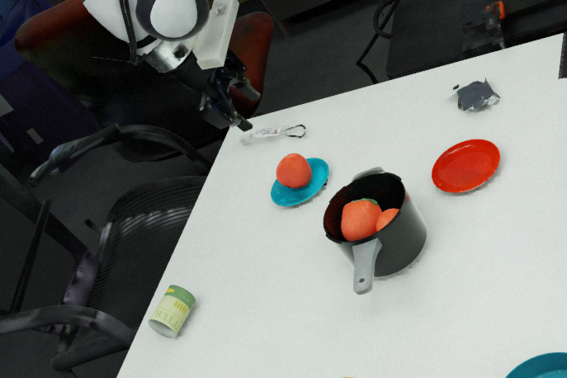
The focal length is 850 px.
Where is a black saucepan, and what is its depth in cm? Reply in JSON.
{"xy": [389, 254], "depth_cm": 102.6}
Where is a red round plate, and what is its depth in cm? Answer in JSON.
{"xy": [474, 165], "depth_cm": 111.7}
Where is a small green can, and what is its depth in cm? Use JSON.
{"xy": [175, 304], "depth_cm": 118.7}
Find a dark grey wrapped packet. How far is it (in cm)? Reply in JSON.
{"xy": [474, 96], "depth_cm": 121.3}
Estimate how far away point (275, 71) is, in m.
3.327
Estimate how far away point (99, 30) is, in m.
2.155
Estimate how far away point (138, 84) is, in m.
2.266
